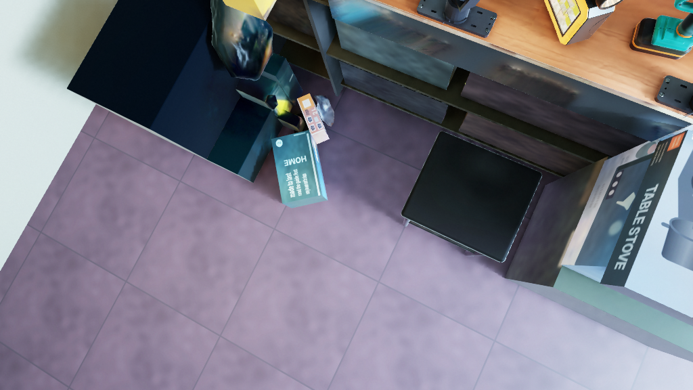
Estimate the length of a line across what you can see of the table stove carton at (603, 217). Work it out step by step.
Real size ≈ 41.8 cm
Opposite edges: (580, 273), (634, 147)
Size in the image = √((634 − 580)² + (273 − 147)²) = 137 px
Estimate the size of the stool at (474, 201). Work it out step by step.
Real size ≈ 38.6 cm
Opposite edges: (418, 176), (521, 222)
Size in the image = √((521 − 418)² + (222 − 176)²) = 113 px
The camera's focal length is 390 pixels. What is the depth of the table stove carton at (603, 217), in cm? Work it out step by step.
Distance from the camera = focal length × real size ÷ size in the image = 390 × 41.8 ÷ 137 = 119.0 cm
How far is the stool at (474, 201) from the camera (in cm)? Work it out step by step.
Distance from the camera = focal length × real size ÷ size in the image = 390 × 38.6 ÷ 113 = 133.2 cm
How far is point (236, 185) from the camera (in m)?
2.07
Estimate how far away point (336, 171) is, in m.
2.02
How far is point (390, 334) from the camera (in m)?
1.86
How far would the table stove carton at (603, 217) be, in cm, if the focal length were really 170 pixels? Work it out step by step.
Distance from the camera = focal length × real size ÷ size in the image = 170 × 41.8 ÷ 137 = 51.9 cm
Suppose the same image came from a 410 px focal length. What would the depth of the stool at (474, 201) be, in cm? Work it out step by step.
Distance from the camera = focal length × real size ÷ size in the image = 410 × 38.6 ÷ 113 = 140.1 cm
